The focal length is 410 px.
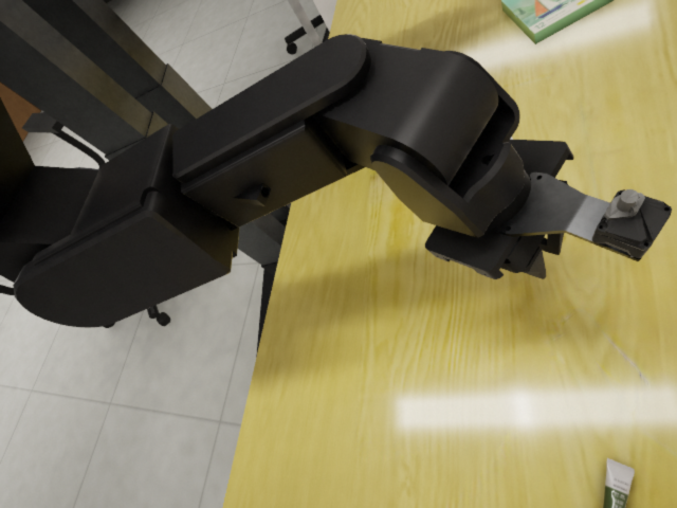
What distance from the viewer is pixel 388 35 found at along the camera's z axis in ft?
2.264

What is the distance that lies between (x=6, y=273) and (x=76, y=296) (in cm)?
5.9

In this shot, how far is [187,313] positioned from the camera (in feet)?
5.548

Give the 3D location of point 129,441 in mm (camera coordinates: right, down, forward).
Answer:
(-790, 710, 1532)

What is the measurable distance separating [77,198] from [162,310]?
157.8cm

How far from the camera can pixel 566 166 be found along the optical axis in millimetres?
448

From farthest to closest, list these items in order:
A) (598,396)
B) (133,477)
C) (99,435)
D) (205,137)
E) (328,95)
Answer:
(99,435) → (133,477) → (598,396) → (205,137) → (328,95)

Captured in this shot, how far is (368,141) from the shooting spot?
0.240 metres

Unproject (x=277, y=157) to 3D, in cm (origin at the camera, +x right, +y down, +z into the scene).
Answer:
(-4.0, -6.3, 26.3)

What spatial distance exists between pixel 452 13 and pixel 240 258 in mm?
1269

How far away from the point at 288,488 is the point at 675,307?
40.8 centimetres

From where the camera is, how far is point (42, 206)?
1.028 ft

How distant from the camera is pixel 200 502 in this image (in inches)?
50.87

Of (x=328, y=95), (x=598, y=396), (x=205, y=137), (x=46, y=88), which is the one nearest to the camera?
(x=328, y=95)

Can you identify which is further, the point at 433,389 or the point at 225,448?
the point at 225,448

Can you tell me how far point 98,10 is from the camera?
1.556 ft

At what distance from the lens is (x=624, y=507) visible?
303 mm

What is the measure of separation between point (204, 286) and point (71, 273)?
148.2cm

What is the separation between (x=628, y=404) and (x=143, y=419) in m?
1.644

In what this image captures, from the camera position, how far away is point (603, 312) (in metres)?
0.371

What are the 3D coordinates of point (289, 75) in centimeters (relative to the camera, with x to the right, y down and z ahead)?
(-3.1, -11.2, 25.4)

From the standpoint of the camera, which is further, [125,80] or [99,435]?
[99,435]

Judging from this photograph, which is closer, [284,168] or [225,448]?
[284,168]
